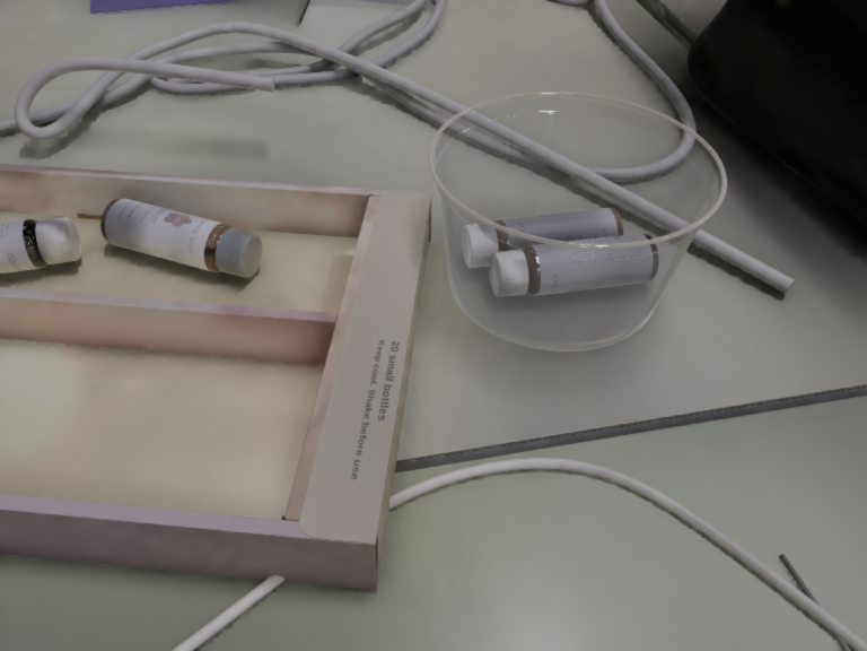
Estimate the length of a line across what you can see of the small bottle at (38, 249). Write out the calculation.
Actual size ≈ 2.2 cm
Opposite edges: (35, 220), (41, 267)
Size in the image = √((41 - 35)² + (267 - 220)²) = 47 px
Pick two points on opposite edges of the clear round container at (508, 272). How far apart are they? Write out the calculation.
Actual size ≈ 11.7 cm
Opposite edges: (444, 241), (725, 191)
Size in the image = √((725 - 444)² + (241 - 191)²) = 285 px
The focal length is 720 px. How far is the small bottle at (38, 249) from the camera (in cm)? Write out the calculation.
Distance from the camera = focal length × actual size / size in the image = 720 × 2.2 / 47 = 33.7 cm
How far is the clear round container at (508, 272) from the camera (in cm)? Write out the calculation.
Distance from the camera = focal length × actual size / size in the image = 720 × 11.7 / 285 = 29.6 cm
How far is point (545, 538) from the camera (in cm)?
25.7
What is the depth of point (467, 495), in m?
0.27
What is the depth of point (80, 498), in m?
0.26
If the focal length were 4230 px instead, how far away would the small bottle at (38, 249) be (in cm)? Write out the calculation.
Distance from the camera = focal length × actual size / size in the image = 4230 × 2.2 / 47 = 198.0 cm
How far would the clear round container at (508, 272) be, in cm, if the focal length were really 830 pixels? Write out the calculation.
Distance from the camera = focal length × actual size / size in the image = 830 × 11.7 / 285 = 34.1 cm
